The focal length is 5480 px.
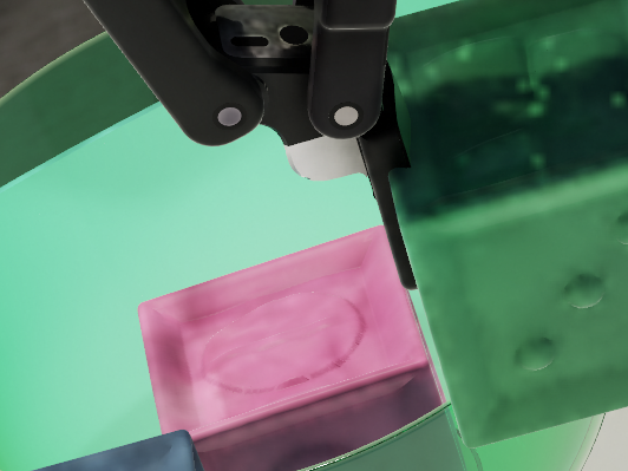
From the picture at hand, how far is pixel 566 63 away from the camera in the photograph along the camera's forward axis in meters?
0.924

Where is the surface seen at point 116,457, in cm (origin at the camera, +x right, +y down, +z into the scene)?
(-3.6, 4.0, 99.9)

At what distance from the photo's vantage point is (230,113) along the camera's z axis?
0.897 metres

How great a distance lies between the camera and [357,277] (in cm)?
110.2

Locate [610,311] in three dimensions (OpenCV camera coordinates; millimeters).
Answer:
(50, 13, 924)

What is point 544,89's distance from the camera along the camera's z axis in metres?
0.921

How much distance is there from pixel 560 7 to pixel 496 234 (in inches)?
1.93

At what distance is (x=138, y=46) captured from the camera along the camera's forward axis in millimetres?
887

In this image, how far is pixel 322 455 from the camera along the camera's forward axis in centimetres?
107.3

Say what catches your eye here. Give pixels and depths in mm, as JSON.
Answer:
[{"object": "green block", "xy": [584, 259], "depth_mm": 916}]

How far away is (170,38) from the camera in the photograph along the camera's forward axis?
886 millimetres

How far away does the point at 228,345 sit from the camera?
109.1cm
